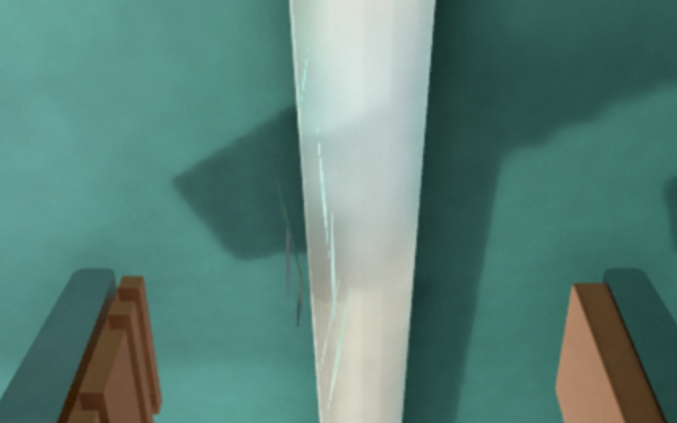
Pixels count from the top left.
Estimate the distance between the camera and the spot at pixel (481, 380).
12 cm.

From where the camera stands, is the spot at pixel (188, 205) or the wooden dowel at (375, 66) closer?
The wooden dowel at (375, 66).

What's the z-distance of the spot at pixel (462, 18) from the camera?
7 cm.

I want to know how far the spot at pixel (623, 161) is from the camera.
9 cm.

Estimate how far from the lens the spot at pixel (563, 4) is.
7 cm.

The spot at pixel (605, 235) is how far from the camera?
9 cm.

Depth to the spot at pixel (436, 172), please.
9 cm.

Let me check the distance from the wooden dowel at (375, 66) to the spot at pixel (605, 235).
4 cm.

